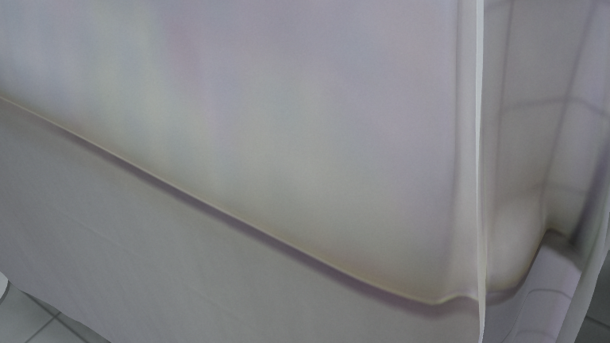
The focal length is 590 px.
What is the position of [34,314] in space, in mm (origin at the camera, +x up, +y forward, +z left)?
(-313, 1283, 591)

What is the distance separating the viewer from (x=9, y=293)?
1.33 meters

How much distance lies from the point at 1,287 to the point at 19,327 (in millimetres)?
124

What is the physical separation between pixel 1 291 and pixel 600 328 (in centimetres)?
126.9

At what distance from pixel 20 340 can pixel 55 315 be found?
81 millimetres

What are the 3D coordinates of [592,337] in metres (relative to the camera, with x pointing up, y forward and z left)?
(-0.317, 1.118, -0.547)

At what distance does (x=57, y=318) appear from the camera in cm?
126.9

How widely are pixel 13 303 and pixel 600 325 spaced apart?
1.24 metres

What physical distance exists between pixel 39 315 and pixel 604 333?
116.4 centimetres

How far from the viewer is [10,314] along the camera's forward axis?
1291 mm

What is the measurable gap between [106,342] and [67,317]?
0.12 metres

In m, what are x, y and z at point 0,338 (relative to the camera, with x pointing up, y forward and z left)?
(-0.355, 1.247, 0.647)

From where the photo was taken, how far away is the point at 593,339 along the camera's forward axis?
1116 millimetres

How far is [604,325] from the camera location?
1134 millimetres

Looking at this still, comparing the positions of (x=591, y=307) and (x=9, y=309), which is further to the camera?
(x=9, y=309)

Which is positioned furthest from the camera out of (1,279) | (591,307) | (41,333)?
(1,279)

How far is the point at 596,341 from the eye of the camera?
1.11m

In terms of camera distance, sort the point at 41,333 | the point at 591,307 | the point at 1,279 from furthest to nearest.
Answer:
the point at 1,279, the point at 41,333, the point at 591,307

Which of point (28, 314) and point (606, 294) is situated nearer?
point (606, 294)

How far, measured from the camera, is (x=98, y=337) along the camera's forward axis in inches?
48.22

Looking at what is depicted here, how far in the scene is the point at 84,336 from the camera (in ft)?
4.04

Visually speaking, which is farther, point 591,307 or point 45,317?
point 45,317

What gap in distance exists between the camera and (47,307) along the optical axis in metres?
1.29
